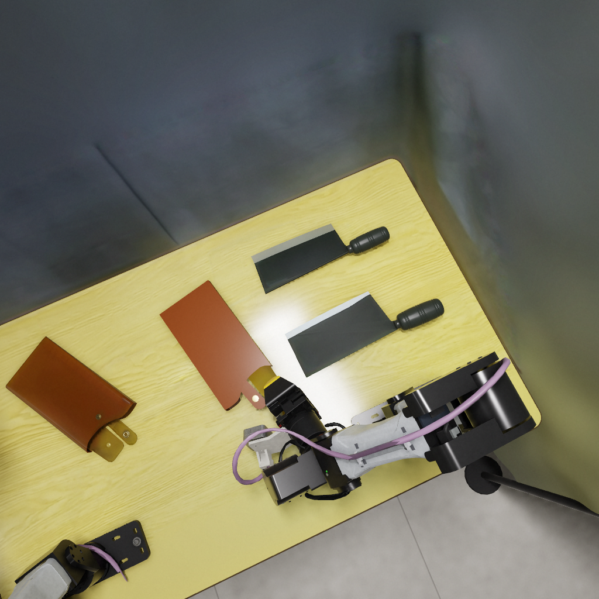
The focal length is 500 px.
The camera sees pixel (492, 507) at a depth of 157.2 cm.
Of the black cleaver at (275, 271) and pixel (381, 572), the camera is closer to the black cleaver at (275, 271).
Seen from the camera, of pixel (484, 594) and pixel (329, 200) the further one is pixel (484, 594).
